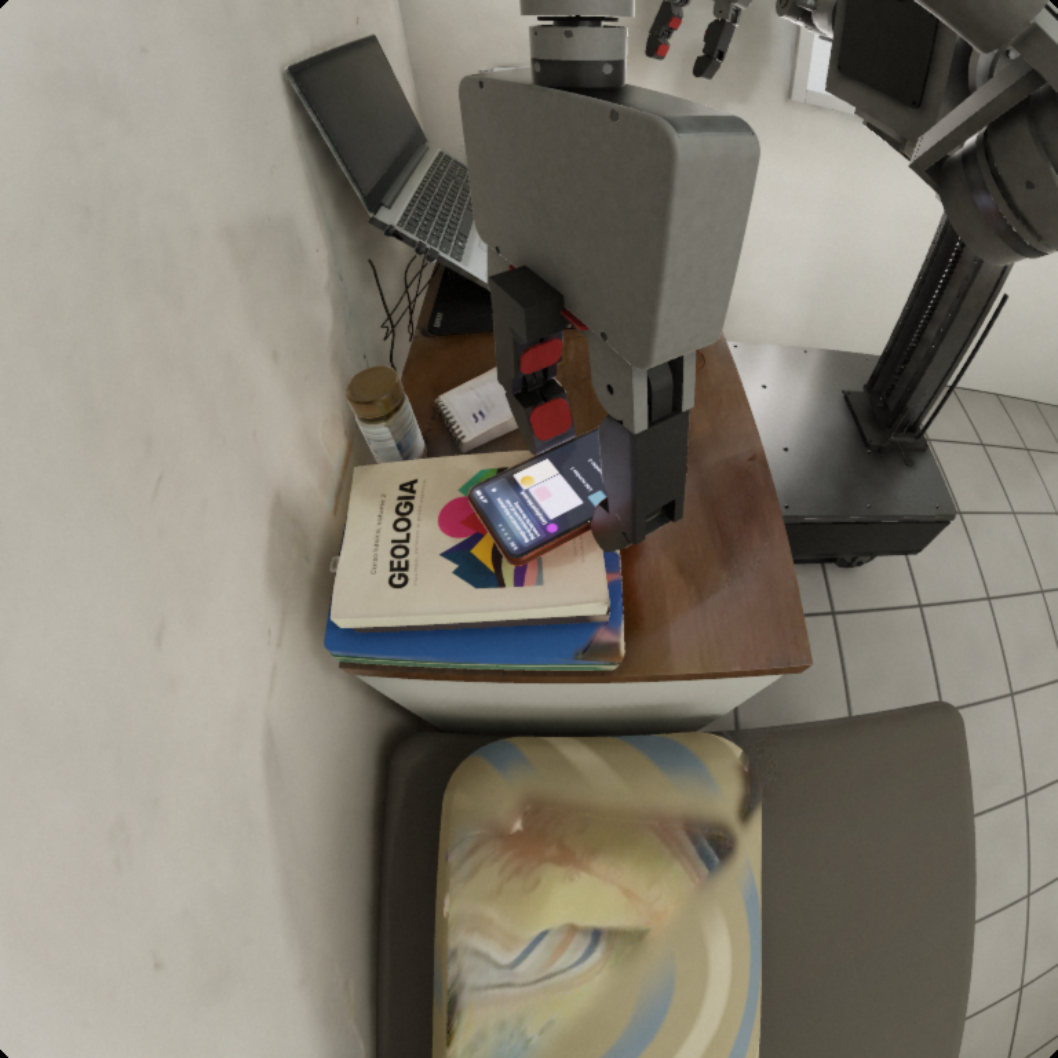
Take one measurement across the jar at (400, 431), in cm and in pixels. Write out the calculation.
Actual size ~ 5.4 cm
Endpoints: (369, 445), (417, 424)
Size in pixels = sqrt((417 - 369)**2 + (445 - 424)**2) = 52 px
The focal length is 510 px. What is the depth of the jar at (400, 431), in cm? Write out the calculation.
Depth = focal length * actual size / size in pixels = 510 * 5.4 / 52 = 53.0 cm
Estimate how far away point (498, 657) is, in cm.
41.8
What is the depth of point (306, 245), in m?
0.501
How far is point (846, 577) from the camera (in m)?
1.222
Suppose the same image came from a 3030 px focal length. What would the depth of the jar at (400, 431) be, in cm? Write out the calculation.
Depth = focal length * actual size / size in pixels = 3030 * 5.4 / 52 = 314.7 cm
